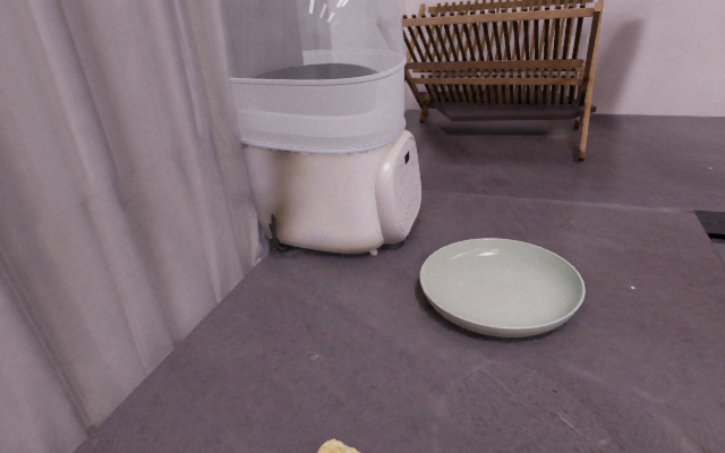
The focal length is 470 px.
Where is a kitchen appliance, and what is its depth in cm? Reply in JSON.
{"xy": [309, 181], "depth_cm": 63.6}
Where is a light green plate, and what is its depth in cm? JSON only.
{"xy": [489, 296], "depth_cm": 60.2}
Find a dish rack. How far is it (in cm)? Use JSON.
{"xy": [559, 103], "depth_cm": 118.4}
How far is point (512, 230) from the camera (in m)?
0.757
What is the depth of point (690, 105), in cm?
122.3
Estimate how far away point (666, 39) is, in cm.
117.5
